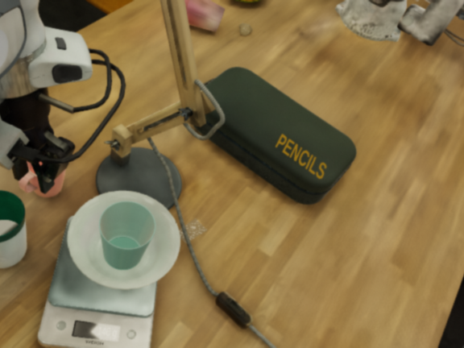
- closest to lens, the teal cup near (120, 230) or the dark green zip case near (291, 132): The teal cup.
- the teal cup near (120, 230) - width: 72 millimeters.
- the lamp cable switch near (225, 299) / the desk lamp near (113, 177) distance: 278 millimeters.
